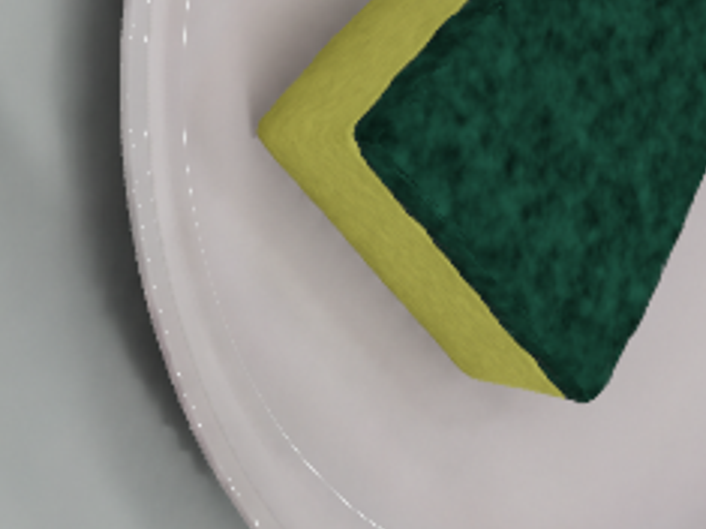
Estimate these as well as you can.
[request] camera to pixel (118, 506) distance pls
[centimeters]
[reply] 24.5 centimeters
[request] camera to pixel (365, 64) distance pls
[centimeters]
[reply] 24.1 centimeters
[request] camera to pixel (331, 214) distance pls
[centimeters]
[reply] 25.3 centimeters
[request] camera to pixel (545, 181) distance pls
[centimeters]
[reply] 24.5 centimeters
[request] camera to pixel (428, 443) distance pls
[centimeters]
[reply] 27.4 centimeters
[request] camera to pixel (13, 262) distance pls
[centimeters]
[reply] 23.2 centimeters
